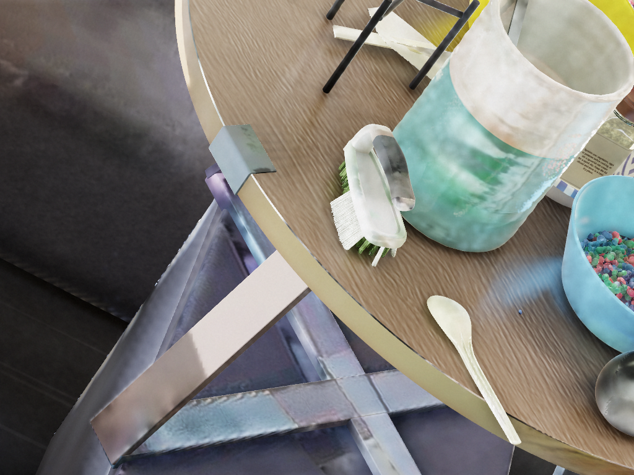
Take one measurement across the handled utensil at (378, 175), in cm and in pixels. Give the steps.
True span: about 10.2 cm
Edges: (360, 253), (390, 129)
Span in pixels = sqrt((390 - 360)^2 + (253 - 129)^2) = 128 px
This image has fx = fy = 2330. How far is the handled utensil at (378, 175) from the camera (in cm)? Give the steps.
Depth = focal length * true span / span in pixels = 2330 * 10.2 / 128 = 185.7 cm
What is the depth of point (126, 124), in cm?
289.3
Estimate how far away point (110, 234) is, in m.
3.01
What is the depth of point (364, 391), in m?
2.36
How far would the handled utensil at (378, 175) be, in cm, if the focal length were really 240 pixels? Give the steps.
Depth = focal length * true span / span in pixels = 240 * 10.2 / 128 = 19.1 cm
